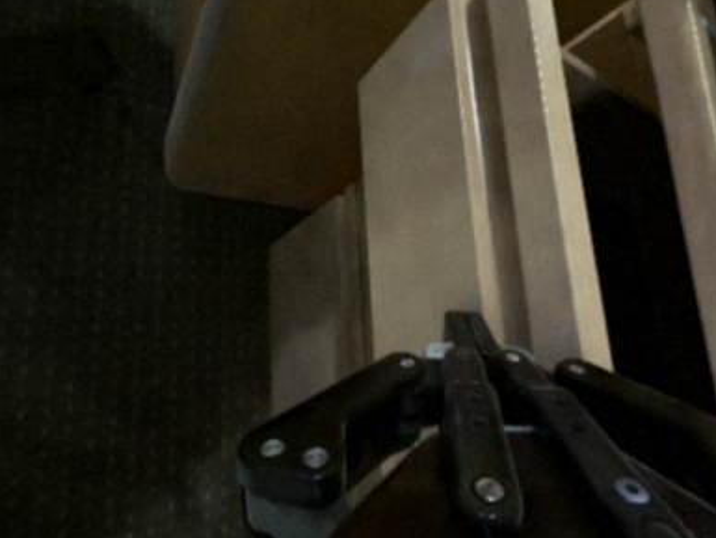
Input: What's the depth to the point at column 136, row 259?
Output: 67.8cm
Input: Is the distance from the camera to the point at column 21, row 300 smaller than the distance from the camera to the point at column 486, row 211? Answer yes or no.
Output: no
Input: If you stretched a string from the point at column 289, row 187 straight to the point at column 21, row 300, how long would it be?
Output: 39.8cm
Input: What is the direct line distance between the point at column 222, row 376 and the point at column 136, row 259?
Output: 23.5cm
